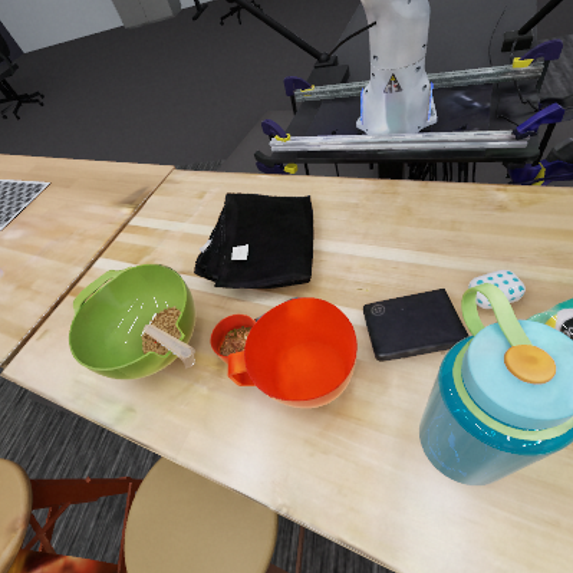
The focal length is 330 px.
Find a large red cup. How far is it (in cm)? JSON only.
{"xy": [273, 358], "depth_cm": 47.6}
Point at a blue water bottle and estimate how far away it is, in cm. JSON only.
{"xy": [476, 455], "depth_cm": 25.1}
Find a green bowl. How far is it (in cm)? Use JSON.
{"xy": [128, 310], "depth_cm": 57.6}
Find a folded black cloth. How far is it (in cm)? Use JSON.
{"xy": [273, 253], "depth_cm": 56.7}
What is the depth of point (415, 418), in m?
0.401
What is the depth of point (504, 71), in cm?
79.0
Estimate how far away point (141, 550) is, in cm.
67.9
